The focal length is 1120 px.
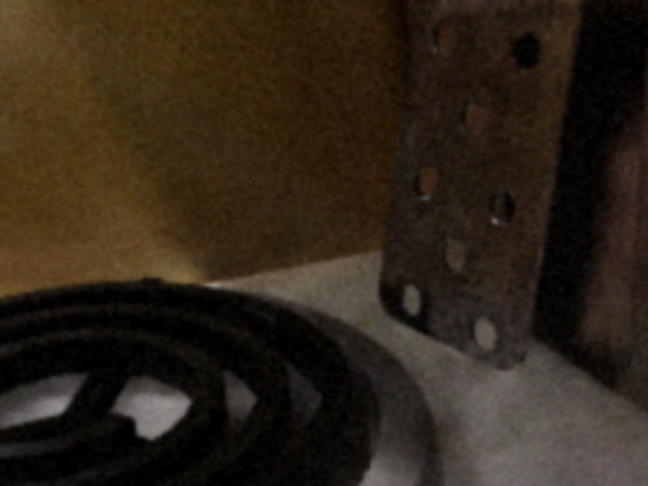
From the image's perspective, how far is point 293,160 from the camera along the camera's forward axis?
0.292m

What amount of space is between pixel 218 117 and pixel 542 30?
0.160 meters

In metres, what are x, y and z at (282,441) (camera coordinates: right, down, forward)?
(-0.007, 0.035, 0.196)

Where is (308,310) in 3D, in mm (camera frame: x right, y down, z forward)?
(-4, 15, 245)

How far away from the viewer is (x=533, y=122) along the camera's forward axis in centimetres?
13.0

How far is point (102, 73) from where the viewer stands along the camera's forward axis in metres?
0.265

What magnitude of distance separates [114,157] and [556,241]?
10.8 centimetres

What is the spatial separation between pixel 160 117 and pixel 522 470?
125mm

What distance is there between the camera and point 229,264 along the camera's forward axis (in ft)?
0.964

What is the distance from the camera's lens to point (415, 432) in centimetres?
19.7

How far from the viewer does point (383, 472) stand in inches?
7.30

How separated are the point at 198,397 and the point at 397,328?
0.075 meters

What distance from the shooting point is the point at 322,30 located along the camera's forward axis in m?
0.283

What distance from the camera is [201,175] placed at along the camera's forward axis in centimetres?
28.3

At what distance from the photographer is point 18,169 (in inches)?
10.40

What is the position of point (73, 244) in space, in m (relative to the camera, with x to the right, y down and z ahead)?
(-0.062, 0.000, 0.275)
